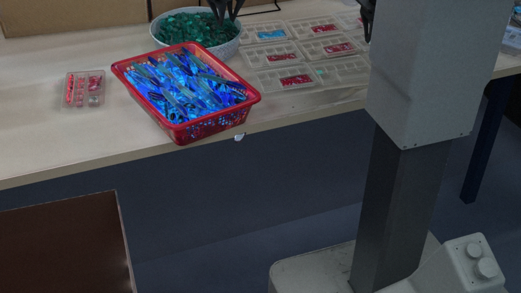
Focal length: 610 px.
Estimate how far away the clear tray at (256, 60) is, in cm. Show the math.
True size ≈ 15.1 cm
Edges: (243, 58), (299, 50)
Size in pixels = √((299 − 243)² + (58 − 50)²) = 57 px
Distance = focal length × true size ÷ size in pixels = 610 × 15.1 ÷ 57 = 161.6 cm
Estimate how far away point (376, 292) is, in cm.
135.9
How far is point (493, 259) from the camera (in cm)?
117.2
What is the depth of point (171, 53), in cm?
147.8
